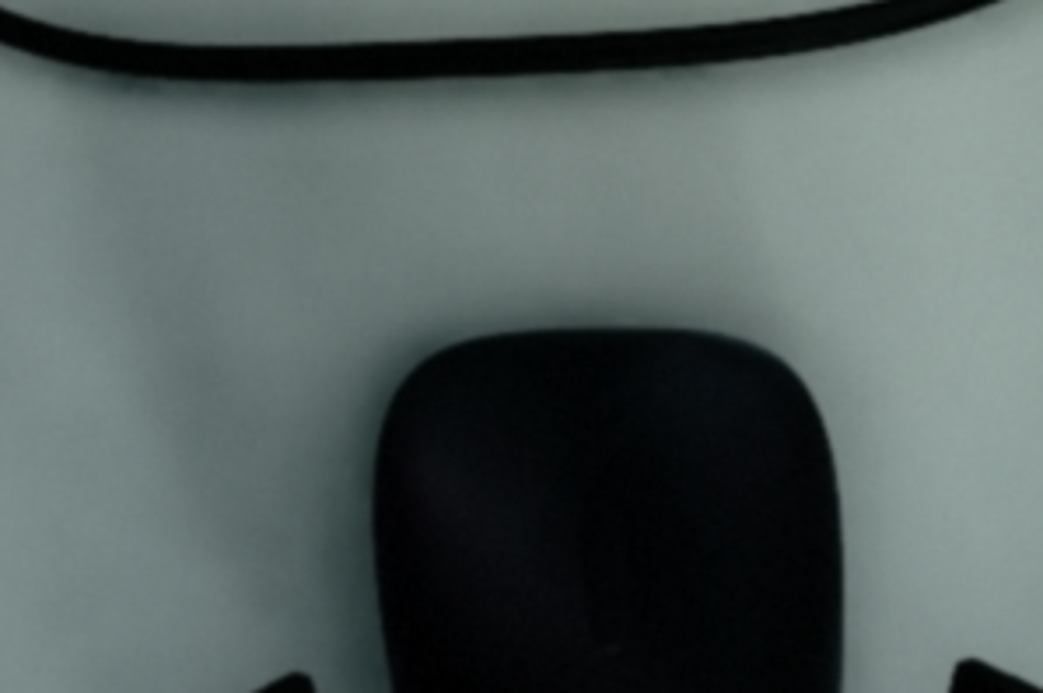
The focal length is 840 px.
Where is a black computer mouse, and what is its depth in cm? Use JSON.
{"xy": [593, 547], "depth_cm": 9.5}
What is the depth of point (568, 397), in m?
0.10
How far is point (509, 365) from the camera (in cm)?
10.2
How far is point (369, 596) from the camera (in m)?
0.13
